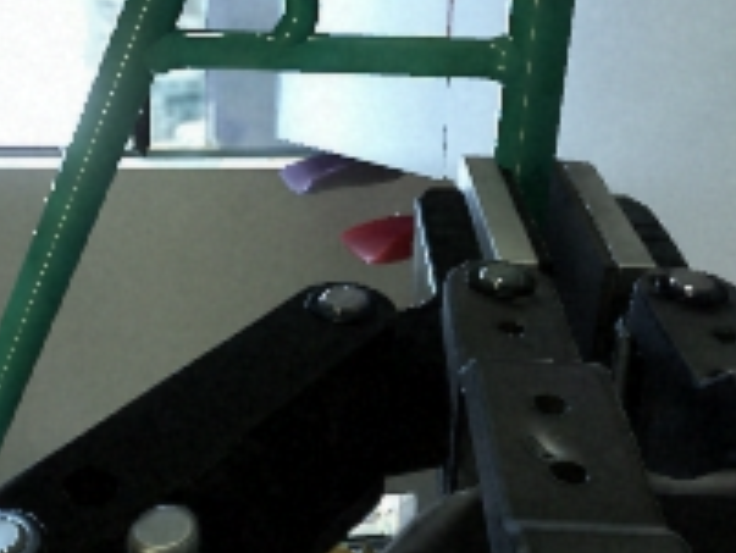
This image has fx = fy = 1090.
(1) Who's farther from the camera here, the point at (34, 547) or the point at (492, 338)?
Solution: Comparing the point at (492, 338) and the point at (34, 547), the more distant object is the point at (492, 338).
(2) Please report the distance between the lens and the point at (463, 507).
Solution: The depth of the point at (463, 507) is 9.3 cm.
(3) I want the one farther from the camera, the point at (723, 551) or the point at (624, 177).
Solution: When the point at (723, 551) and the point at (624, 177) are compared by camera distance, the farther is the point at (624, 177).
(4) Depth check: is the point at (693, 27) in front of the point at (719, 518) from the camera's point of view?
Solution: No
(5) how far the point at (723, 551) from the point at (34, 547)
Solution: The direct distance between the point at (723, 551) and the point at (34, 547) works out to 5.3 cm.
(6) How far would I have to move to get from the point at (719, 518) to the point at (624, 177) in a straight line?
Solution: Going straight from the point at (719, 518) to the point at (624, 177) covers 121.2 cm.
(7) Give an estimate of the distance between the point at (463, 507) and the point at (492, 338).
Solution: Measured in 3D, the distance from the point at (463, 507) to the point at (492, 338) is 2.4 cm.
